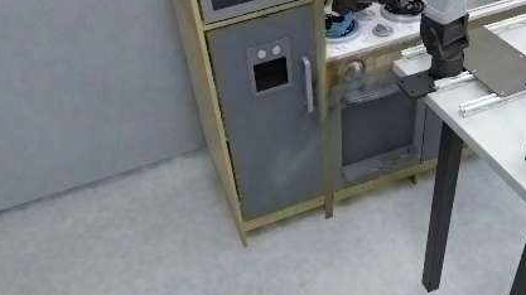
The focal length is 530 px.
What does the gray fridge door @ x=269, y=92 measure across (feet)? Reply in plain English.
Something like 0.8 ft.
